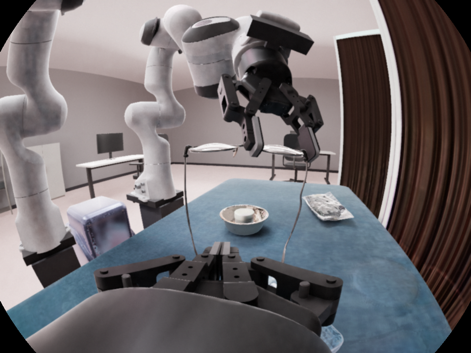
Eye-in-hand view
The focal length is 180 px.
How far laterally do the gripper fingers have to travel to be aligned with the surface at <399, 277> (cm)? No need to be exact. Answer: 34 to the right
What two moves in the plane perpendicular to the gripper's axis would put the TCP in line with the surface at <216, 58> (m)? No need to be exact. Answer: 0.02 to the left, then 0.29 up
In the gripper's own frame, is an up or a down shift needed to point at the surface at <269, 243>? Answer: down
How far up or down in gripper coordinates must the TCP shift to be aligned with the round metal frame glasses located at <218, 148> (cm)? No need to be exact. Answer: 10 up
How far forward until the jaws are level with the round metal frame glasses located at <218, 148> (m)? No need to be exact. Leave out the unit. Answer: 0.02
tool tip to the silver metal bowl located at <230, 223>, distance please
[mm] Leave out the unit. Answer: 300
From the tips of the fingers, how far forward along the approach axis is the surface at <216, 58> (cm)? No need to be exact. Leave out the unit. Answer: 11
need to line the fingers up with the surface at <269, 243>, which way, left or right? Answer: right
